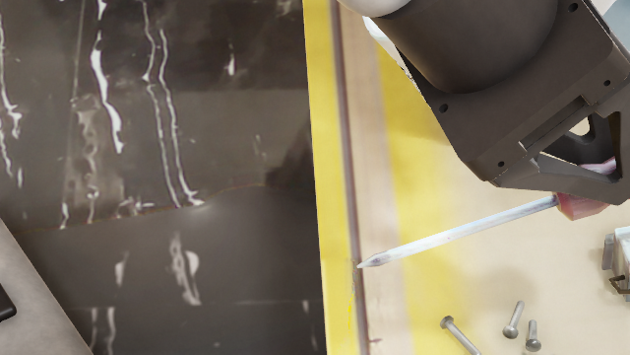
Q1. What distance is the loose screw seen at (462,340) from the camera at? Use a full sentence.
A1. The estimated depth of the loose screw seen at (462,340) from the camera is 2.5 ft.

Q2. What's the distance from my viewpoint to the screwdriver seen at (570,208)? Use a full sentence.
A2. In this image, the depth of the screwdriver seen at (570,208) is roughly 2.2 ft.

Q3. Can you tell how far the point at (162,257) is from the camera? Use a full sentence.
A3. From the viewpoint of this photo, the point at (162,257) is 5.0 ft away.

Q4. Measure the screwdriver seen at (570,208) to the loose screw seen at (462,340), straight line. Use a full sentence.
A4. The actual distance between the screwdriver seen at (570,208) and the loose screw seen at (462,340) is close to 0.4 ft.

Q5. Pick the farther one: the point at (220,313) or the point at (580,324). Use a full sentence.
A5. Of the point at (220,313) and the point at (580,324), the one sitting further away is the point at (220,313).

